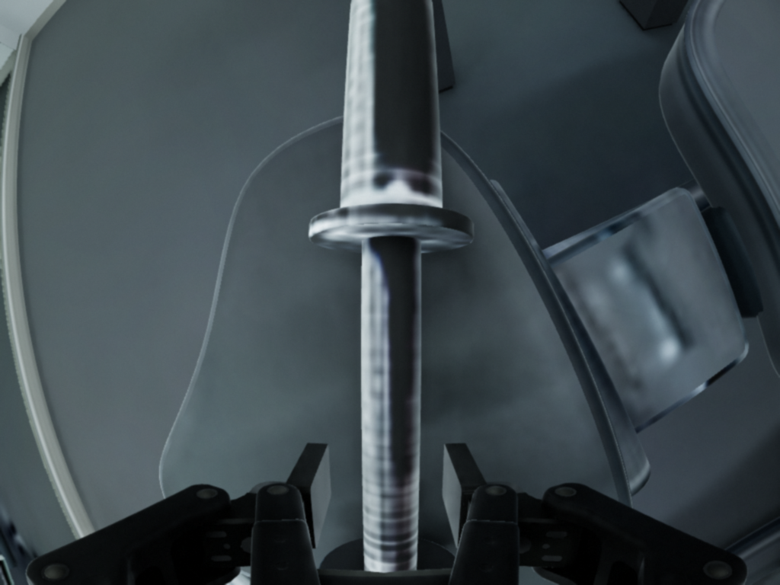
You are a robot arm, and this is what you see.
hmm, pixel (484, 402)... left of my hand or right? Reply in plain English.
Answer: To reach pixel (484, 402), the hand has to go right.
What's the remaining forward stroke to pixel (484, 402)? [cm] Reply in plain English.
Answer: The along-axis distance from the fingertips to pixel (484, 402) works out to 5.3 centimetres.
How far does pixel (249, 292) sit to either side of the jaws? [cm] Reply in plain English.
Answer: Compared with the fingertips, pixel (249, 292) sits off to the side by 8.4 centimetres left.
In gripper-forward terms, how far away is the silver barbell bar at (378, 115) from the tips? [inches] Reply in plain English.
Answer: Moving straight along its axis, the tool tip reaches the level of the silver barbell bar at (378, 115) after 0.4 inches.
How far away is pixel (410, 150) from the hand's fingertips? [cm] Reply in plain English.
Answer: Pixel (410, 150) lies roughly 12.5 centimetres from the fingertips.
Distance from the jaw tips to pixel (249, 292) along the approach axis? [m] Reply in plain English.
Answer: To be level with pixel (249, 292), the gripper must still advance 0.091 metres.
